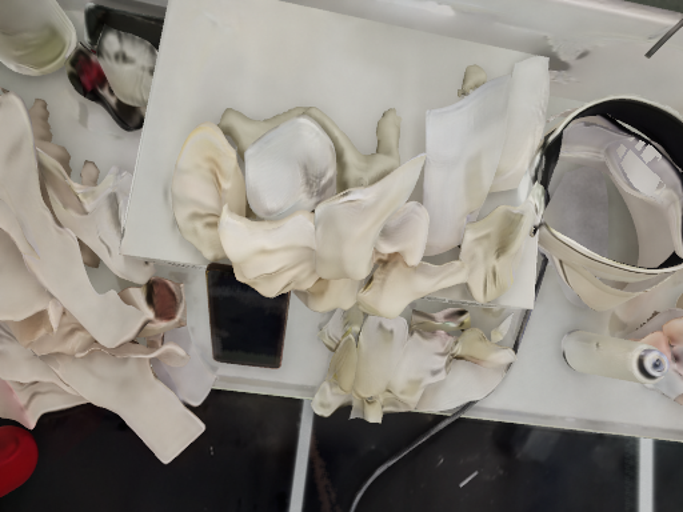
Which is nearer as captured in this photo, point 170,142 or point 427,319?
point 170,142

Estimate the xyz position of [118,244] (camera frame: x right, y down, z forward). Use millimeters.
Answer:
(-229, -12, 440)

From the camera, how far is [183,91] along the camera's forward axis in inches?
15.66

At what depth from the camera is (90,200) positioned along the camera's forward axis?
0.440 metres

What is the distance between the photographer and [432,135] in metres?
0.377

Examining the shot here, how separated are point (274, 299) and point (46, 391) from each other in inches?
10.53

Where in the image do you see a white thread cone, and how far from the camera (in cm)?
(575, 342), 51.8 cm

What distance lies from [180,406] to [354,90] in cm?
37.0

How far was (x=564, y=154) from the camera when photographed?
1.614ft

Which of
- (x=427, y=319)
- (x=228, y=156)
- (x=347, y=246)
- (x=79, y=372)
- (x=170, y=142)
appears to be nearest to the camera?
(x=347, y=246)

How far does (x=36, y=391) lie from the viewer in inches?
17.48

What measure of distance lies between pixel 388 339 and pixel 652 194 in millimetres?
330

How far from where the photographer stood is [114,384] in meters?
0.432

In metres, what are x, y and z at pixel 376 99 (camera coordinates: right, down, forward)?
(0.035, -0.154, 0.423)

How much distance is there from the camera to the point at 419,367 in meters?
0.488

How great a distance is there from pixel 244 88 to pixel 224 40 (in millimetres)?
51

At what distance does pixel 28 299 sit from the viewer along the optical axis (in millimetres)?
385

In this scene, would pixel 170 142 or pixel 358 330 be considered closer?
pixel 170 142
